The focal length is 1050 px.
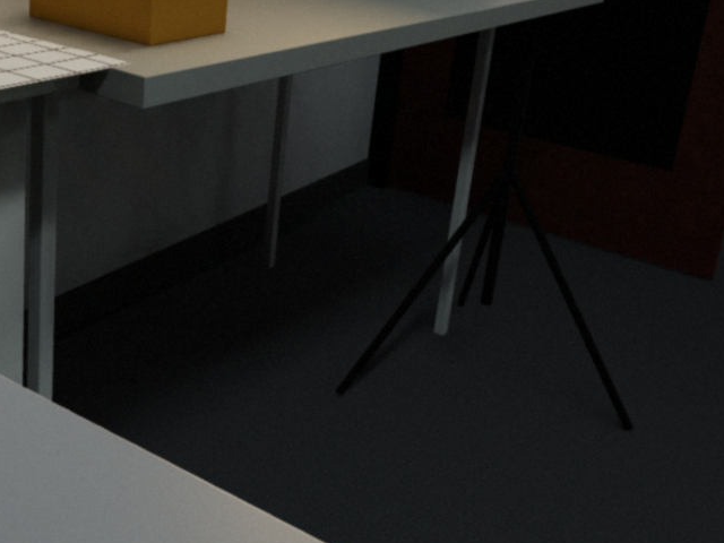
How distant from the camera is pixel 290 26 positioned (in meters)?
1.236

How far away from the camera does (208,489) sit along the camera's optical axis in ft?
0.946

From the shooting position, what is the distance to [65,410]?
1.028 feet

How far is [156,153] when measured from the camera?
2.137 m

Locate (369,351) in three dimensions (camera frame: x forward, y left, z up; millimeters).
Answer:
(1942, -10, -142)

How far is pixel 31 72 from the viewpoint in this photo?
2.979 ft

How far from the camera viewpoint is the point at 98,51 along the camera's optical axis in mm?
1013

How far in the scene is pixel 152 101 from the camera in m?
0.957

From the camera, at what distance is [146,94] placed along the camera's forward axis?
94.8cm

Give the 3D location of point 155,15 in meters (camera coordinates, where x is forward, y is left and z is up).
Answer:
(1.044, 0.211, 0.262)
